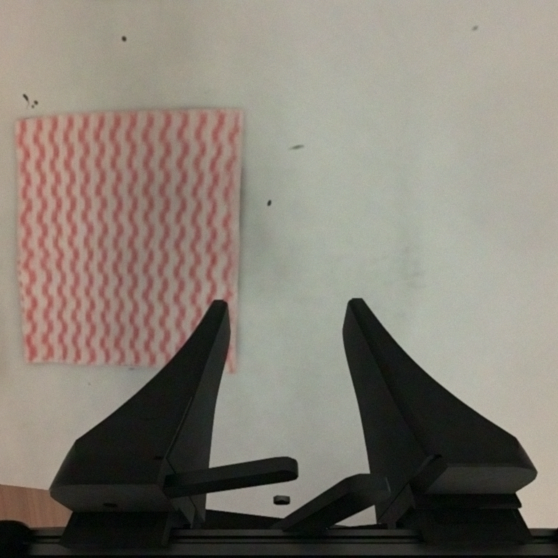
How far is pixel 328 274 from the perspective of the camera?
0.801 ft

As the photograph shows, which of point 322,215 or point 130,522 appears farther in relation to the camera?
point 322,215

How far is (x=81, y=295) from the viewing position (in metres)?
0.276

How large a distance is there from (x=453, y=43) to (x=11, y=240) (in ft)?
1.392

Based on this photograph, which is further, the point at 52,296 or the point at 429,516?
the point at 52,296

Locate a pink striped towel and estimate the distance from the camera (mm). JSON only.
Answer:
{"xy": [105, 276], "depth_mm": 271}

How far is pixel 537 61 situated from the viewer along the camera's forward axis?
0.211 metres

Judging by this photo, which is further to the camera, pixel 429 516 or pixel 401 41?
pixel 401 41

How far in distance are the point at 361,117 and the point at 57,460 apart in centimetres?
43.7

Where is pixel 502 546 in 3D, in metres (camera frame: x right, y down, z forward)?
(0.051, 0.061, 0.066)

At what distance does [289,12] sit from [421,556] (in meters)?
0.324

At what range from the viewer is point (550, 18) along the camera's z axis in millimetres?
208

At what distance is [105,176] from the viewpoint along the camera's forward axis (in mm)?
263

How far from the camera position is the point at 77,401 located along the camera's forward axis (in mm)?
289

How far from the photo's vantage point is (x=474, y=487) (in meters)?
0.065

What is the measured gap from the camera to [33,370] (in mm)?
293

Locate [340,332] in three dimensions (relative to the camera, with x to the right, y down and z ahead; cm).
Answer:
(5.2, 4.6, 24.7)

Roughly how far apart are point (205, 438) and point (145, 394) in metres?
0.028
